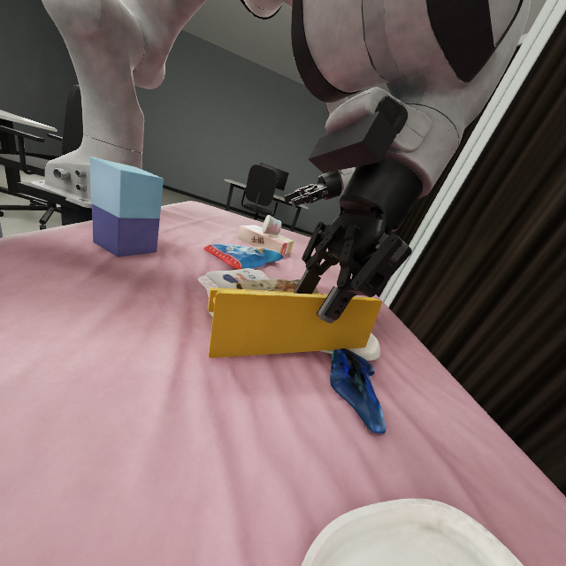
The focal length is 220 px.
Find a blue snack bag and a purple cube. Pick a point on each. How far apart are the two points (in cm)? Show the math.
Blue snack bag: pixel (224, 251), depth ≈ 49.2 cm
Purple cube: pixel (112, 234), depth ≈ 35.2 cm
Offset across the image ≈ 14.2 cm
Depth offset = 49.2 − 35.2 = 14.0 cm
Total distance = √(offset across the image² + depth offset²) = √(14.2² + 14.0²) = 19.9 cm
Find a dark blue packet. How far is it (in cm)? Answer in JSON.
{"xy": [357, 391], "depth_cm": 24.5}
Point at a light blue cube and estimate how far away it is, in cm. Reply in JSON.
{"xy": [125, 200], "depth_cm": 33.2}
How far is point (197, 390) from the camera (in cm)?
19.9
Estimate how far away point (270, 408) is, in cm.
20.6
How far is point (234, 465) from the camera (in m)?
0.157
